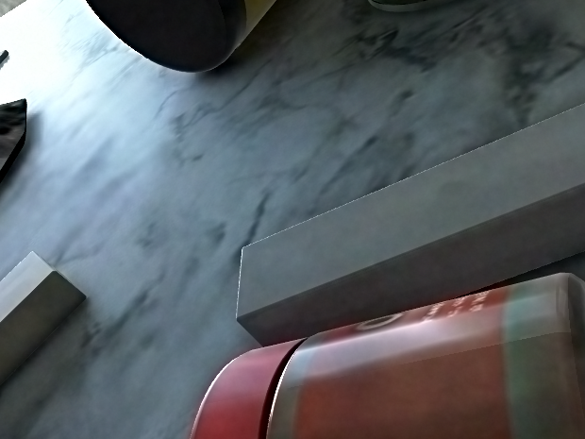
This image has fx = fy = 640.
(1) Compared to the light grey rectangular block at pixel (304, 290), how much farther from the lens is the spot at (33, 383)? No need to be exact.
Solution: 6 centimeters.
(2) Compared to the spot at (278, 341), how much farther from the lens is the spot at (21, 380)? No need to be exact.
Solution: 6 centimeters.
(3) Compared to the spot at (148, 420), how much farther from the lens is the spot at (292, 111)? No need to be exact.
Solution: 7 centimeters.
(4) Compared to the spot at (434, 252), how much farther from the lens is the spot at (139, 180)? No need to be exact.
Solution: 13 centimeters.
(5) Any idea how far the spot at (434, 252) is from the light grey rectangular block at pixel (304, 290)? No need to be exact.
Solution: 3 centimeters.
(6) Find the real distance, not the image one, between the spot at (292, 111) and the spot at (139, 180). No need to be exact.
Solution: 7 centimeters.
